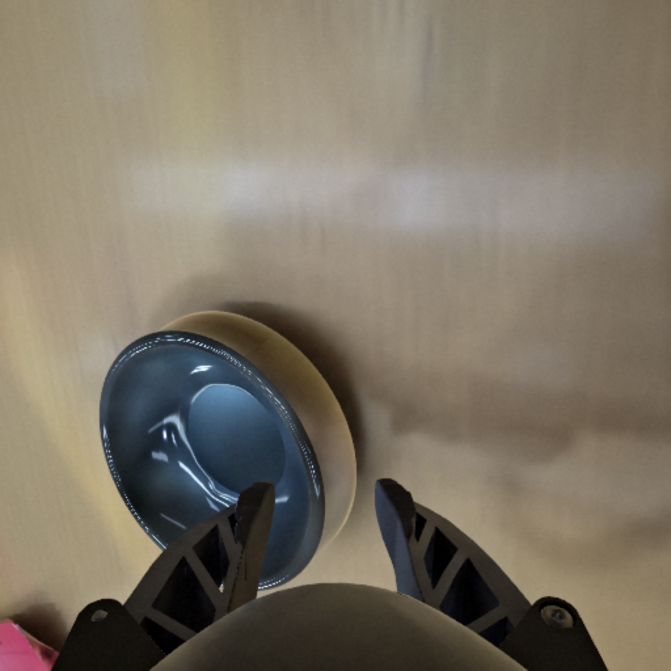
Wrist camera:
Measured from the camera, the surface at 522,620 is 9.9 centimeters away.
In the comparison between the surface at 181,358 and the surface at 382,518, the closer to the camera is the surface at 382,518.
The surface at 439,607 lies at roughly 11.0 centimeters from the camera.
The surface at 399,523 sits 13.9 centimeters from the camera.
